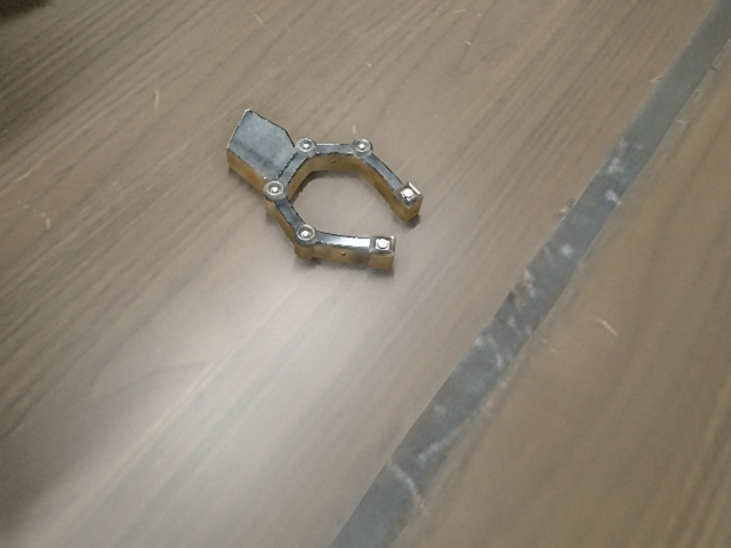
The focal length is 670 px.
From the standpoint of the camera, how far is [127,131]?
0.932 ft

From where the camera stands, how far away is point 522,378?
0.802 feet

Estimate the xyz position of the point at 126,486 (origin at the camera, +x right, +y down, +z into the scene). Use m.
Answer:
(-0.077, 0.068, 0.214)

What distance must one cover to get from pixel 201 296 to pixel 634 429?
16.5 centimetres

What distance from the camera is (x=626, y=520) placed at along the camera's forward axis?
223mm

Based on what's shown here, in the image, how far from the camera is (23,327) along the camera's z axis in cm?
23.7

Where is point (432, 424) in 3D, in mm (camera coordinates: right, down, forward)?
(23, 52, 233)

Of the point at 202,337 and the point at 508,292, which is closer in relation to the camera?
the point at 202,337

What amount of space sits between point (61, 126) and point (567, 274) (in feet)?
0.72

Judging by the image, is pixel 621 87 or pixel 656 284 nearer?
pixel 656 284

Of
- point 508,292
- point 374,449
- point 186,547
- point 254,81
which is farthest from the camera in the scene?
point 254,81

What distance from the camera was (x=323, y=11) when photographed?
0.33 meters

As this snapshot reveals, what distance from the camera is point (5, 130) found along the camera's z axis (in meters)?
0.28

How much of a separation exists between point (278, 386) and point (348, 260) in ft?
0.19

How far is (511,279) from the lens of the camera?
265mm

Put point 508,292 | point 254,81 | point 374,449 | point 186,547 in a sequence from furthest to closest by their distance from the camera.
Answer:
1. point 254,81
2. point 508,292
3. point 374,449
4. point 186,547

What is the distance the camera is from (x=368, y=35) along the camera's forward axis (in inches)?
12.83

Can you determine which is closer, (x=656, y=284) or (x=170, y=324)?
(x=170, y=324)

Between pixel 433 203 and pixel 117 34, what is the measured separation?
169 mm

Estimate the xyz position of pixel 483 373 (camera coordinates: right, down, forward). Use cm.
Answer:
(4.3, 3.7, 24.4)

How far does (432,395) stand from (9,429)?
0.14 metres

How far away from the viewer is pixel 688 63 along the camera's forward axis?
33.6 centimetres

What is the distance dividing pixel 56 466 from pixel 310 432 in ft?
0.27
